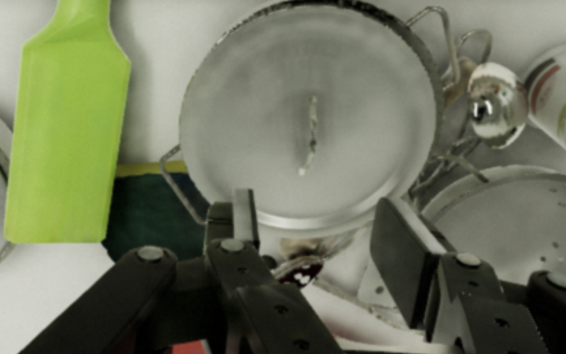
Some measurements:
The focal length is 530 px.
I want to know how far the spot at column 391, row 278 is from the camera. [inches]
The spot at column 391, row 278 sits about 6.1 in away.
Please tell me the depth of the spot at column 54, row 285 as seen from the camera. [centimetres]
Approximately 28.5 cm.
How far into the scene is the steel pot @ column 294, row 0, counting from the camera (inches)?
I'd estimate 7.2 in.
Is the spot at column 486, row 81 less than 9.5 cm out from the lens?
Nope.
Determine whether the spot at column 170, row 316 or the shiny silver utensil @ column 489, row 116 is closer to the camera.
The spot at column 170, row 316 is closer.
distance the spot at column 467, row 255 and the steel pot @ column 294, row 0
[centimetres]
My estimate is 10.3 cm.
